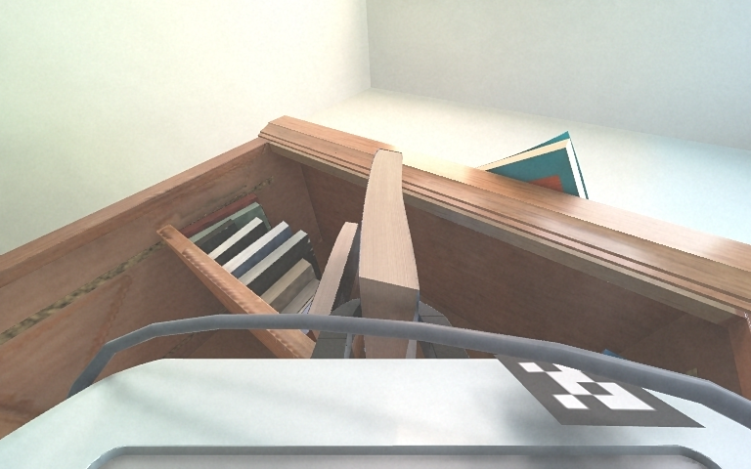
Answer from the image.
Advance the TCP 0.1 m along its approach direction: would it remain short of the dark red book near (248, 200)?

yes

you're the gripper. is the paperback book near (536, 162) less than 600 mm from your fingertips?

yes

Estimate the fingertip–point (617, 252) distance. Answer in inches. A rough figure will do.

10 in

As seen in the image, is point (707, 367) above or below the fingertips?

below

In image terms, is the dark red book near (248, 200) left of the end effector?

yes

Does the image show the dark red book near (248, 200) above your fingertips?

yes

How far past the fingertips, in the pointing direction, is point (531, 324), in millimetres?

276 mm

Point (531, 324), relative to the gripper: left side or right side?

right

